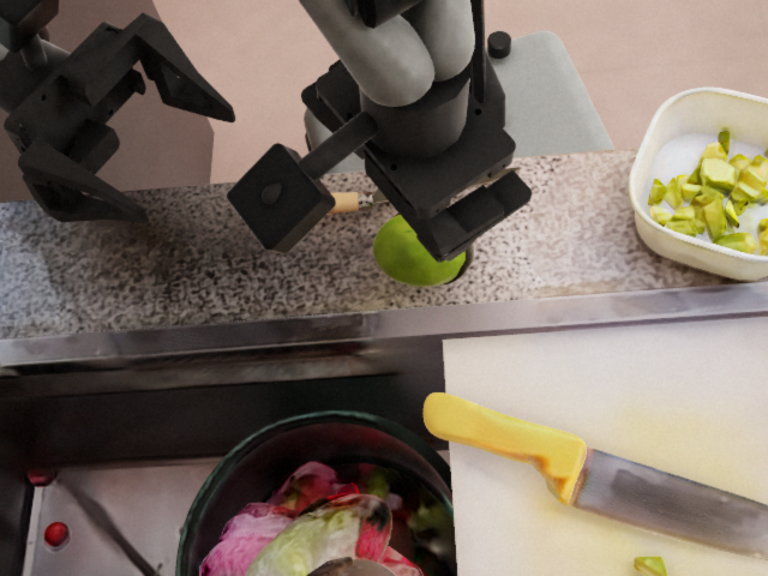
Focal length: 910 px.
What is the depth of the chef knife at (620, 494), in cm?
61.1
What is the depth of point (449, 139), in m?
0.476
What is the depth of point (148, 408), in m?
0.764
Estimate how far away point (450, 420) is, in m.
0.626
